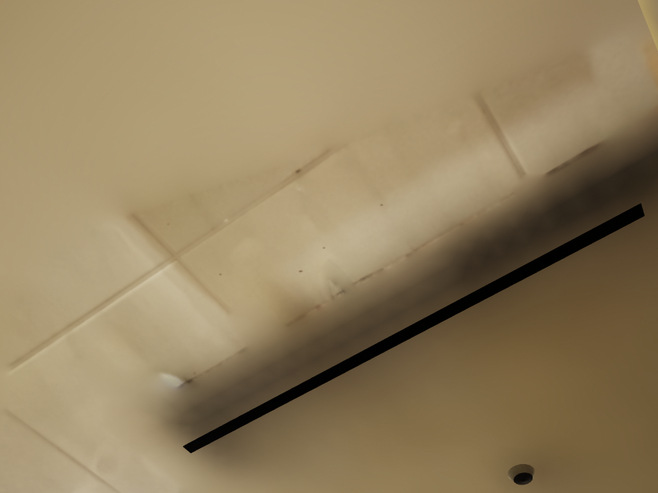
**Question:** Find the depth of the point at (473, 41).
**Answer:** The estimated depth of the point at (473, 41) from the camera is 0.479 meters.

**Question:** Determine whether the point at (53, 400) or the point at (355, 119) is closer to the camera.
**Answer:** Comparing the point at (53, 400) and the point at (355, 119), the smaller distance from the camera belongs to the point at (355, 119).

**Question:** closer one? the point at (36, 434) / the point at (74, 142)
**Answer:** Comparing how far the point at (36, 434) and the point at (74, 142) are from the camera, the nearer is the point at (74, 142).

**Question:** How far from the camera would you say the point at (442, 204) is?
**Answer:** Seen from the camera, the point at (442, 204) lies at a depth of 0.557 meters.

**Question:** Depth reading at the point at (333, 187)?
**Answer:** The camera sees the point at (333, 187) at a depth of 0.549 meters.

